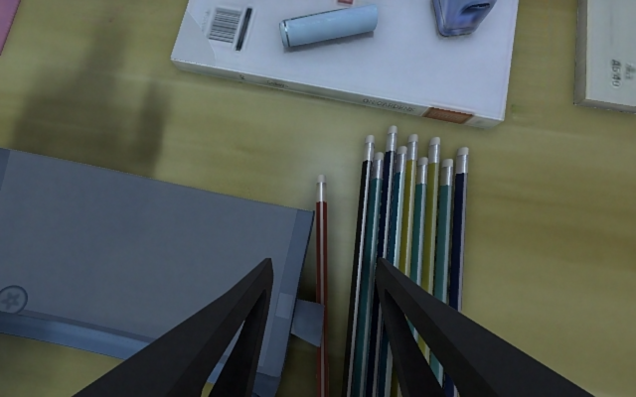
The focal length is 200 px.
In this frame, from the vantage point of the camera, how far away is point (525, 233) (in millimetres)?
136

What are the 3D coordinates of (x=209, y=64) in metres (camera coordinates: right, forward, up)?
(-0.078, 0.143, 0.097)

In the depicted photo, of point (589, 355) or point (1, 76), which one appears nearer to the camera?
point (589, 355)

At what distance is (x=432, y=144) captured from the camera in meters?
0.140

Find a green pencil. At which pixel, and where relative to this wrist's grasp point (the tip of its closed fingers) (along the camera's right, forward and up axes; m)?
[414, 248], offset (0.060, 0.024, 0.004)

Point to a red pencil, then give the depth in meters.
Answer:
(324, 275), 0.128 meters

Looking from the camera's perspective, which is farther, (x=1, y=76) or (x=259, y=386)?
(x=1, y=76)

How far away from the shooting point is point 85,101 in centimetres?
15.1

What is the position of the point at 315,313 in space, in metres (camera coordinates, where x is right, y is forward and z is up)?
(-0.002, 0.121, -0.070)

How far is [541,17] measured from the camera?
0.158 metres

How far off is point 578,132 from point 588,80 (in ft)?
0.118

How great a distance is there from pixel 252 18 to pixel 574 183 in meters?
0.258

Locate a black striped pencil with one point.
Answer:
(367, 182)

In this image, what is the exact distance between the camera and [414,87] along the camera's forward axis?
137mm

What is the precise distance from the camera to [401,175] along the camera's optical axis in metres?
0.135

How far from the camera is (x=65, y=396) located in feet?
0.411

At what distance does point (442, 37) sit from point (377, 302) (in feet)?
0.616

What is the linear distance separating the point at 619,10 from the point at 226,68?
295 mm

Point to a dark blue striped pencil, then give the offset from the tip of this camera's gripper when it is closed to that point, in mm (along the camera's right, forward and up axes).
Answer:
(461, 153), offset (97, 32, 68)

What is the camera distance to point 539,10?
15.8 cm
